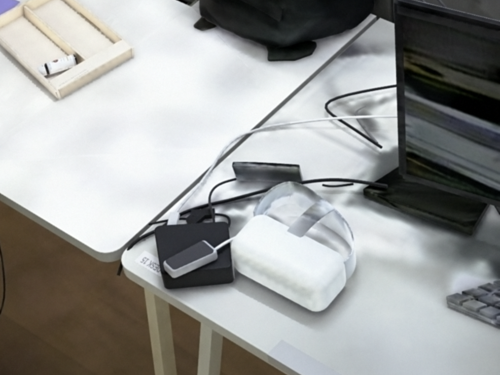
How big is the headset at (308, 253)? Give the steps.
Actual span ≈ 18.4 cm
Opposite edges: (253, 216), (347, 279)
Span in pixels = sqrt((347 - 253)^2 + (279 - 216)^2) = 113 px
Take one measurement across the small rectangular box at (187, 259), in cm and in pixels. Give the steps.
Actual span ≈ 8.6 cm
Opposite edges: (166, 271), (213, 247)
Span in pixels = sqrt((213 - 166)^2 + (271 - 247)^2) = 53 px
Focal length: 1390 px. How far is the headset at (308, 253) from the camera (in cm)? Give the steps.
Depth = focal length * actual span / span in pixels = 1390 * 18.4 / 113 = 226.3 cm
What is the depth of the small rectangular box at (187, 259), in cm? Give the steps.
Depth = focal length * actual span / span in pixels = 1390 * 8.6 / 53 = 225.5 cm
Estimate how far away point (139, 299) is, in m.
3.244
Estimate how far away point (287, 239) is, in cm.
222.6
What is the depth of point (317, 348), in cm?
216.7
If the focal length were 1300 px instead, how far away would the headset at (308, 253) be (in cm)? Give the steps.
Depth = focal length * actual span / span in pixels = 1300 * 18.4 / 113 = 211.7 cm
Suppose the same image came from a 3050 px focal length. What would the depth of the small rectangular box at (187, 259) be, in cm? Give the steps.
Depth = focal length * actual span / span in pixels = 3050 * 8.6 / 53 = 494.9 cm
